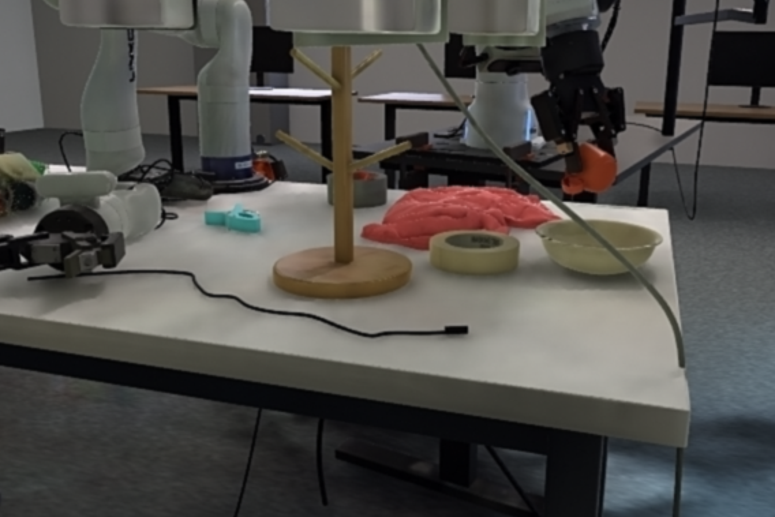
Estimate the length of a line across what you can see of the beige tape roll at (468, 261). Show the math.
True size: about 11.1 cm
Edge pixels: (430, 253), (519, 253)
Size in pixels = 519 - 430 = 89 px
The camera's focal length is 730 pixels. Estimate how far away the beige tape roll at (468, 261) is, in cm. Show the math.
Distance = focal length * true size / size in pixels = 730 * 11.1 / 89 = 91.0 cm
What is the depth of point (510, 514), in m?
1.671
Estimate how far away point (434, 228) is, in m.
1.015
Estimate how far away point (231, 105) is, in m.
1.328
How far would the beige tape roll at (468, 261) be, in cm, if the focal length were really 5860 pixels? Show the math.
Distance = focal length * true size / size in pixels = 5860 * 11.1 / 89 = 730.9 cm
